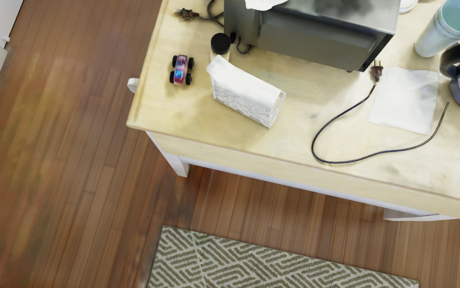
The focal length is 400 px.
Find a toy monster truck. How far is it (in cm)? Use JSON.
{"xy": [181, 65], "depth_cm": 94.6}
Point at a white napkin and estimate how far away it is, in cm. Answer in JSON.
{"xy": [402, 95], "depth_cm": 99.3}
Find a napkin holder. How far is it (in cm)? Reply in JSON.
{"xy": [272, 116], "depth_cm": 87.2}
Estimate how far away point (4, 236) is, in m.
1.76
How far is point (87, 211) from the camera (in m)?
1.79
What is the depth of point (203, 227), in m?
1.78
